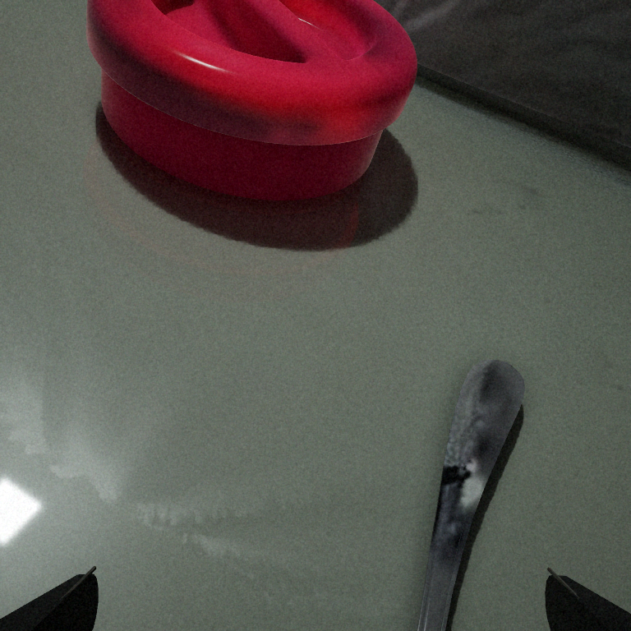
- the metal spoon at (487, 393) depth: 224 mm
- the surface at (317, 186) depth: 277 mm
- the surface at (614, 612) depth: 75 mm
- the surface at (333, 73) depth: 248 mm
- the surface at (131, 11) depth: 243 mm
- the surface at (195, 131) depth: 250 mm
